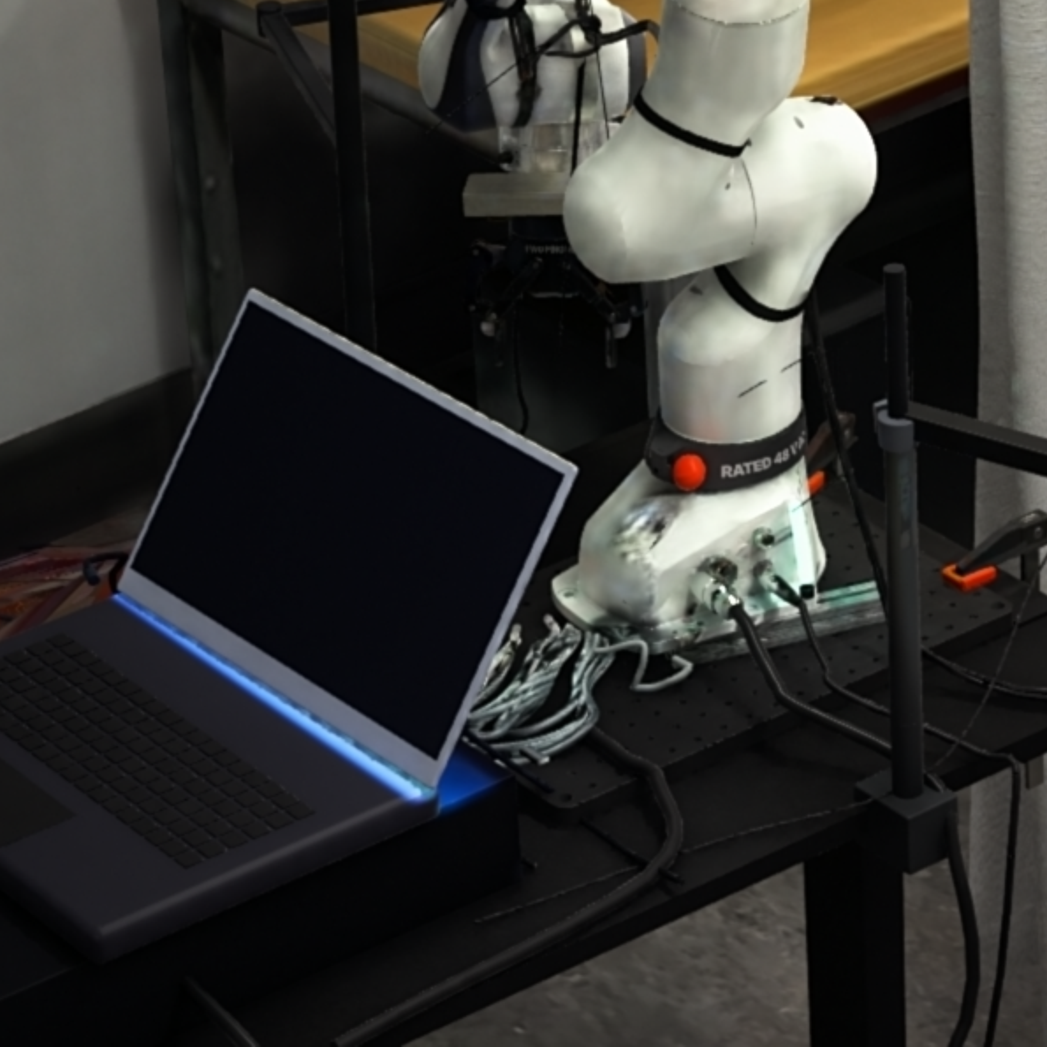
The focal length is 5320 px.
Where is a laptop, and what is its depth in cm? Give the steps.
Position in the image: (331, 518)
Opposite edges: (0, 888), (483, 415)
Span in the image = √((483 − 0)² + (888 − 415)²) = 676 px
Real span ≈ 49.0 cm
Distance = focal length × real span / span in the image = 5320 × 49.0 / 676 = 385.6 cm
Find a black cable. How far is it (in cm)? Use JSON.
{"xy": [963, 1025], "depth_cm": 404.7}
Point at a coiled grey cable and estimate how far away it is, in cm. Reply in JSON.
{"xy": [519, 702], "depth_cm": 408.1}
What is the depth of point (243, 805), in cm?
381.2
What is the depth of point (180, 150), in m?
5.949
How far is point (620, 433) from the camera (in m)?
4.557
